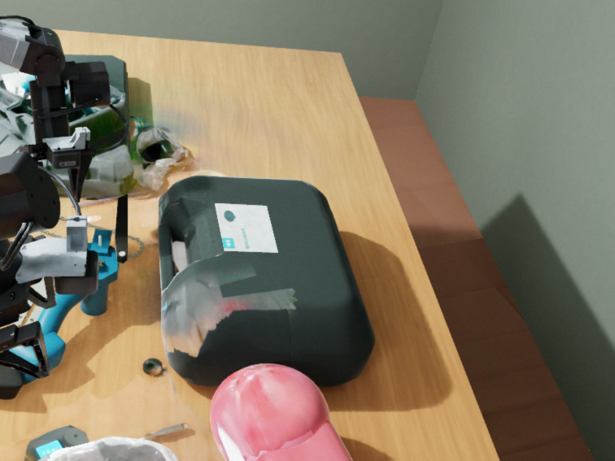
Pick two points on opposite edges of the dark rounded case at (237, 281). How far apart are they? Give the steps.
Physical span ≈ 30.3 cm
Edge pixels: (160, 281), (356, 281)
Span in the image = 356 - 160 = 196 px
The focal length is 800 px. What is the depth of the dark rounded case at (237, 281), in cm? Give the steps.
Depth = focal length × physical span / span in the image = 800 × 30.3 / 196 = 123.7 cm
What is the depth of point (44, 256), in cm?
79.2
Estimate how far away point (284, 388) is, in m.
1.034
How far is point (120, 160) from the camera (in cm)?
155.7
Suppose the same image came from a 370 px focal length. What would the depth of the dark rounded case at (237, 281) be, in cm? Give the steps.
Depth = focal length × physical span / span in the image = 370 × 30.3 / 196 = 57.2 cm
